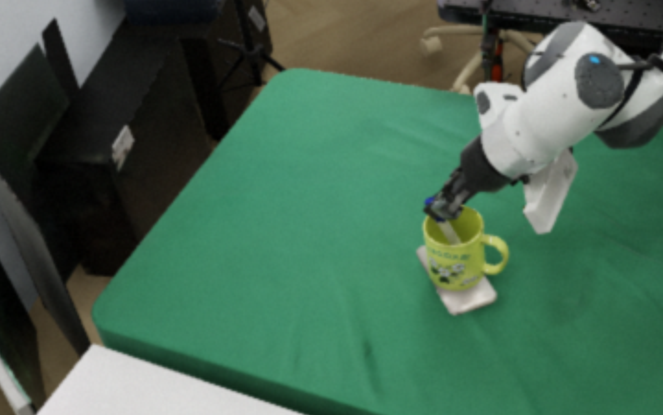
<question>Which is closer to where the photo was taken from, pixel (x=347, y=133) or pixel (x=564, y=54)?</question>
<answer>Pixel (x=564, y=54).</answer>
<question>What's the depth of pixel (x=13, y=257) in this frame (feet)? Round it.</question>
<answer>8 ft.</answer>
<question>What's the distance to pixel (x=638, y=47) from the camera position (feet)? Round it.</question>
<answer>6 ft.</answer>
<question>Give the 3D distance separating pixel (x=564, y=54) and pixel (x=13, y=257). Answer in feet. Round it.</question>
<answer>6 ft.</answer>
